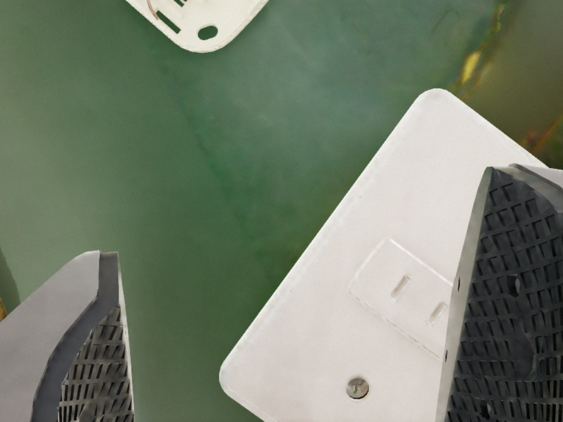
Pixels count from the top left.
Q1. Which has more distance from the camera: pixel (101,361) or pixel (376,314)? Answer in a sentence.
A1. Of the pair pixel (376,314) and pixel (101,361), the one farther out is pixel (376,314).

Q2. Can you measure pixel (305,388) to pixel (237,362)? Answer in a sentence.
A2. Taking depth into account, pixel (305,388) and pixel (237,362) are 0.022 m apart.

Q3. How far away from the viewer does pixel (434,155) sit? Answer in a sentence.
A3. The z-distance from the camera to pixel (434,155) is 0.191 m.

